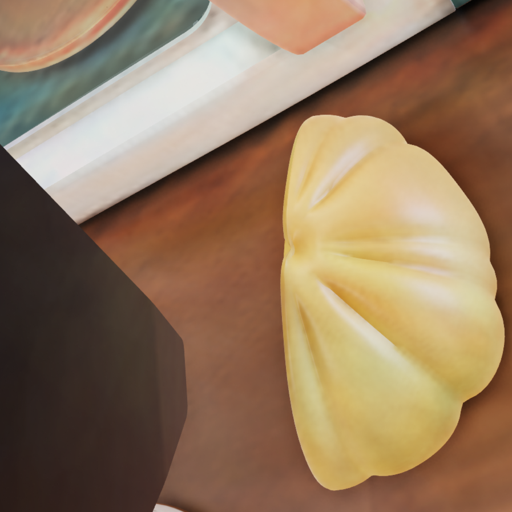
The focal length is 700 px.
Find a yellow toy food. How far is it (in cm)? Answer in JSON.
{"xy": [378, 228], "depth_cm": 10.1}
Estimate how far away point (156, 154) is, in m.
0.169
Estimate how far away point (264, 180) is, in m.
0.171
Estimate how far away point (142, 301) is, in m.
0.076
